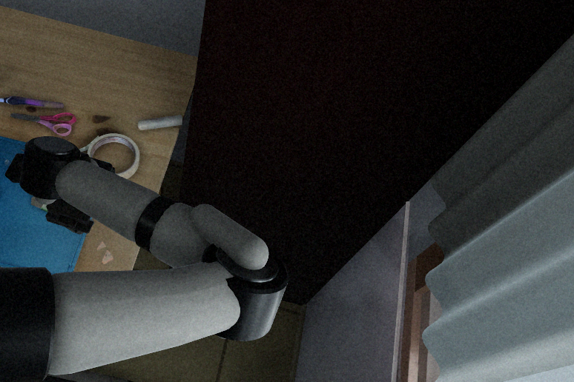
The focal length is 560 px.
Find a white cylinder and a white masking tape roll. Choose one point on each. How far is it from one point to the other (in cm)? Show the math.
White cylinder: pixel (152, 123), depth ≈ 113.7 cm
White masking tape roll: pixel (132, 144), depth ≈ 110.3 cm
Gap in the image plane ≈ 5.7 cm
Depth gap = 113.7 - 110.3 = 3.4 cm
Distance = √(gap in the image plane² + depth gap²) = √(5.7² + 3.4²) = 6.6 cm
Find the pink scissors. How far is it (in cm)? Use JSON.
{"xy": [44, 118], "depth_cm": 111.3}
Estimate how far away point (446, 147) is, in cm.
97.0
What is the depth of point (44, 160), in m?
0.637
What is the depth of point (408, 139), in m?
0.973
